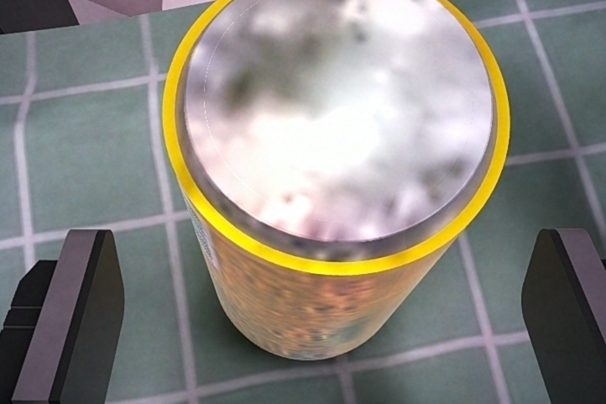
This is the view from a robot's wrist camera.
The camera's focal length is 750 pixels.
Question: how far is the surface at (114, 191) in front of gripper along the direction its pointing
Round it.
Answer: Still 6 centimetres.

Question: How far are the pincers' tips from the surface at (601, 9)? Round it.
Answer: Distance is 14 centimetres.

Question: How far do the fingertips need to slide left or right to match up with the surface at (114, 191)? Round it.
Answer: It's 5 centimetres left.

